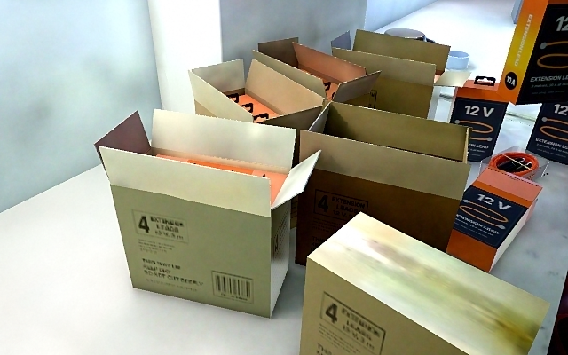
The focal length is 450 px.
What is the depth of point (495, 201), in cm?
84.4
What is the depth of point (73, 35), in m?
0.876
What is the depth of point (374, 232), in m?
0.533
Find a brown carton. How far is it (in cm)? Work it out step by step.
Position in the image: (235, 222)
Endpoints: (110, 185), (290, 225)
Size in the image = sqrt((290 - 110)**2 + (225 - 185)**2) = 184 px
Actual size ~ 25.6 cm
Depth = focal length * actual size / size in the image = 450 * 25.6 / 184 = 62.6 cm
